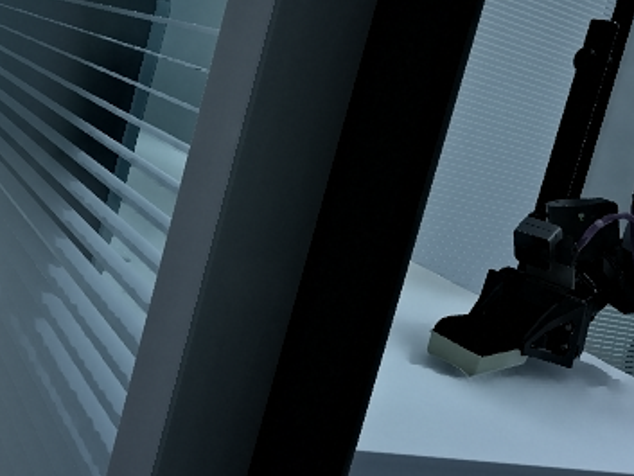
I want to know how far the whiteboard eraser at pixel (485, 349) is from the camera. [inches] ~35.0 inches
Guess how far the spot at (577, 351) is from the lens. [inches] ~39.5 inches
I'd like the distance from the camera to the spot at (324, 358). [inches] ~17.7 inches
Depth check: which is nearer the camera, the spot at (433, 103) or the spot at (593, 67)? the spot at (433, 103)
